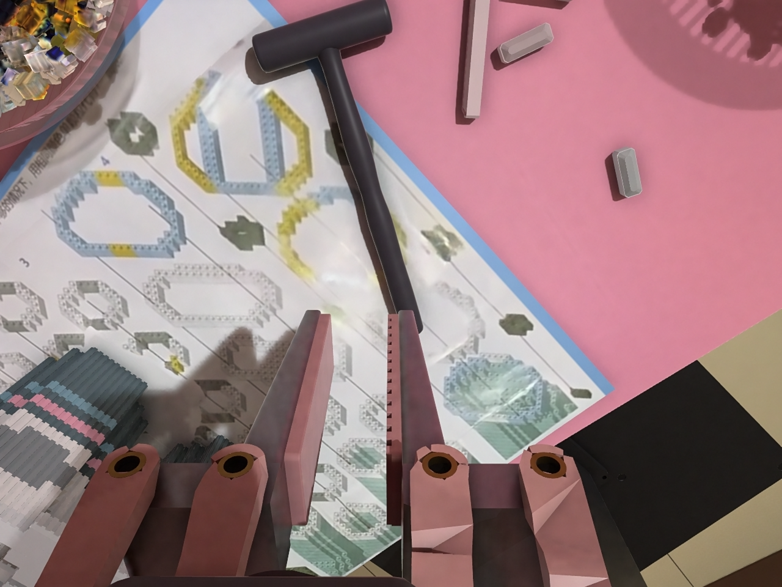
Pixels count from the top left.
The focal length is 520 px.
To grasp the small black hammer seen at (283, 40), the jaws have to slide left.
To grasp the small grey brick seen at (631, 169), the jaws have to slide right.
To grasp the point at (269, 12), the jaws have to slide left.
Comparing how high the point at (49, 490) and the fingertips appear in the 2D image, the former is lower.
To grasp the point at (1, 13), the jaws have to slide left.
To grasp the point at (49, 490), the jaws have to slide left.
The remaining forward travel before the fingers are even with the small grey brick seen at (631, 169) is 0.09m.
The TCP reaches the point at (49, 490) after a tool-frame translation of 0.12m left, 0.07m down and 0.01m forward.
